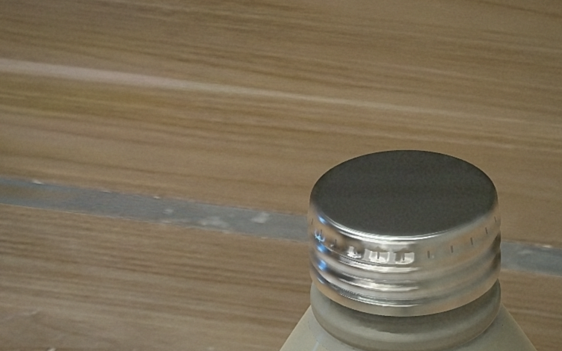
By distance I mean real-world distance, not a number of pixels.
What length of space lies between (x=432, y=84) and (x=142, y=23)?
138 millimetres

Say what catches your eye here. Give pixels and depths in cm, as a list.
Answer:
- silver bottle cap (390, 225): 43.4 cm

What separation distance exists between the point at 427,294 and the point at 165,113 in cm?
46.0

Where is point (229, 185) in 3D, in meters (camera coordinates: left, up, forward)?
(0.019, -0.004, 0.833)

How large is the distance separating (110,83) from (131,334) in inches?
7.45

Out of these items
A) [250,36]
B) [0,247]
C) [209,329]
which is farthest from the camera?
[250,36]

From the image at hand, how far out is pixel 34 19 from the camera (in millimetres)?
970

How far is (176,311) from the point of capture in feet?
2.49

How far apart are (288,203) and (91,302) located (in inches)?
3.61

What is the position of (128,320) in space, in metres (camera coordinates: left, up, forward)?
(0.051, -0.048, 0.755)

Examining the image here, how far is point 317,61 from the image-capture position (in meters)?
0.92

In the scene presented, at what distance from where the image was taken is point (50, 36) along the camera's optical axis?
95.4 cm

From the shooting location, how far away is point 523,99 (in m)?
0.88

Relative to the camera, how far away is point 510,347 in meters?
0.45

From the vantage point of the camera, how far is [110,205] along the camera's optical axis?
82.4 cm

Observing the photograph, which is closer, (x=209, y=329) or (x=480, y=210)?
(x=480, y=210)

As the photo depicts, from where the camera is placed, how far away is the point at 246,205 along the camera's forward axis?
32.26 inches

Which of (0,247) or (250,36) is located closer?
(0,247)
